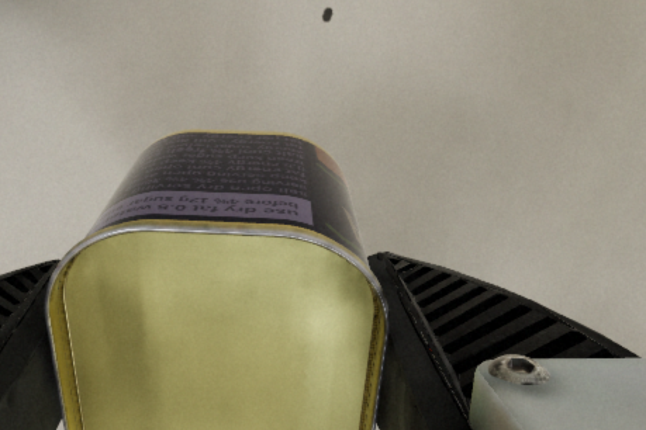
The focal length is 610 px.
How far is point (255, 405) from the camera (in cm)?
10.9
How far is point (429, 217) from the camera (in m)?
0.278
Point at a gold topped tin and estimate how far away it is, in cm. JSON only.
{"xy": [287, 339], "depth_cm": 10.2}
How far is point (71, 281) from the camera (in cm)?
10.0
